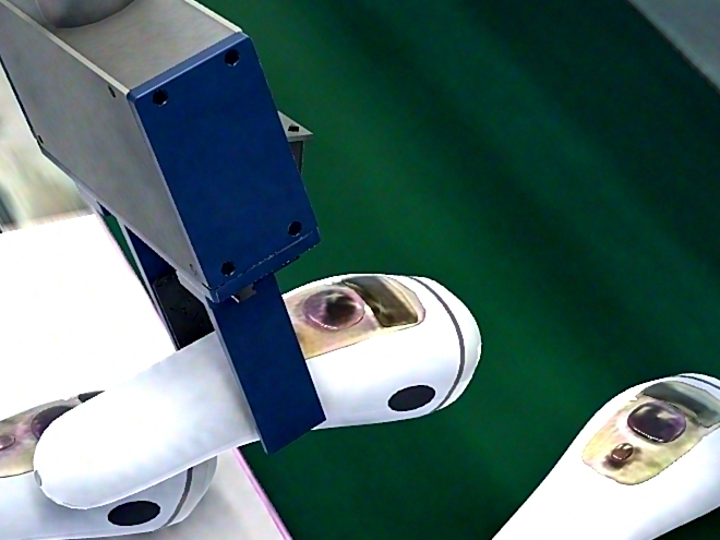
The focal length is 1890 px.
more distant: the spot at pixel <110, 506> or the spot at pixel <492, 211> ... the spot at pixel <492, 211>
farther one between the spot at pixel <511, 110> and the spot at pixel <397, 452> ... the spot at pixel <511, 110>
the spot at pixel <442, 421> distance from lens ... 893 millimeters
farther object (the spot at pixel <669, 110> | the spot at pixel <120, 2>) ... the spot at pixel <669, 110>
